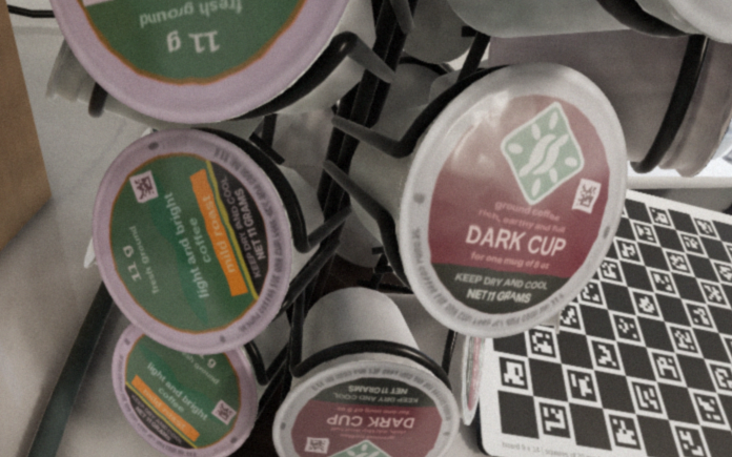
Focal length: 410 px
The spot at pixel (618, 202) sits 9cm from the camera.
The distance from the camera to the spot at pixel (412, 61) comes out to 19cm.
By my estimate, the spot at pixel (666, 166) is 10cm from the camera.
